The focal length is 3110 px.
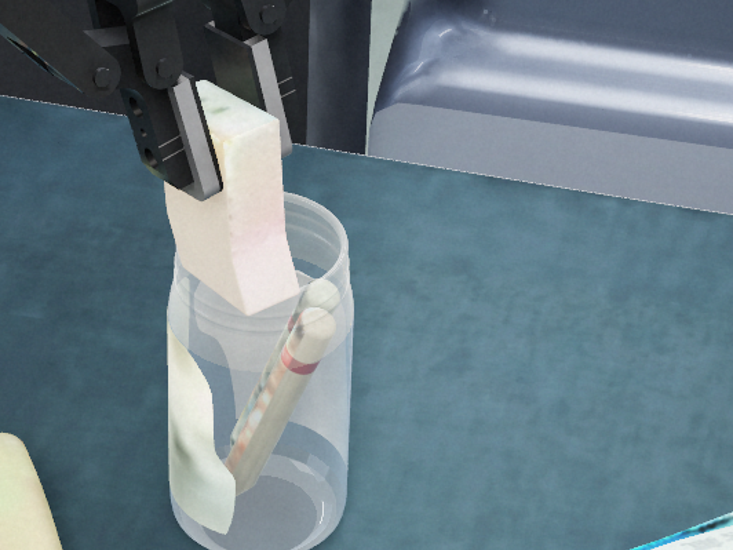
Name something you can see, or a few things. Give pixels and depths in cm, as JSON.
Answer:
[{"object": "small block", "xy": [250, 237], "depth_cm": 85.2}]

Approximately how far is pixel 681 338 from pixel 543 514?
0.105 meters

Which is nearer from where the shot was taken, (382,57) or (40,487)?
(40,487)

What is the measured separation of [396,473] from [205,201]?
0.200 meters

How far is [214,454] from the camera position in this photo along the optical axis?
956 millimetres

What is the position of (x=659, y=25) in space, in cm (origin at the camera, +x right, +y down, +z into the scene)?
(12.0, -10.2, 127.7)

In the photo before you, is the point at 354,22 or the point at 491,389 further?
the point at 354,22

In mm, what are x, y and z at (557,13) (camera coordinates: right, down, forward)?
(79, -108, 1283)

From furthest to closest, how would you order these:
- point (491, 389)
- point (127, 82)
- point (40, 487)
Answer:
1. point (491, 389)
2. point (40, 487)
3. point (127, 82)

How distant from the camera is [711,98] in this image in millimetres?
1274

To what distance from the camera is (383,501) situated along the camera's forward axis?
3.330ft

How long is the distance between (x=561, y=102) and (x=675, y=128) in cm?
4.8

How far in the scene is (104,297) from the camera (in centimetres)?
109.1

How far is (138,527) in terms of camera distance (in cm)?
100.2

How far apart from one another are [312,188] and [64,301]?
110 millimetres

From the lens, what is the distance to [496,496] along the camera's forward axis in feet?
3.341

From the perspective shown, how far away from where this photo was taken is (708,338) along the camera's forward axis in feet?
3.558

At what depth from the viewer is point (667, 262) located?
43.96 inches
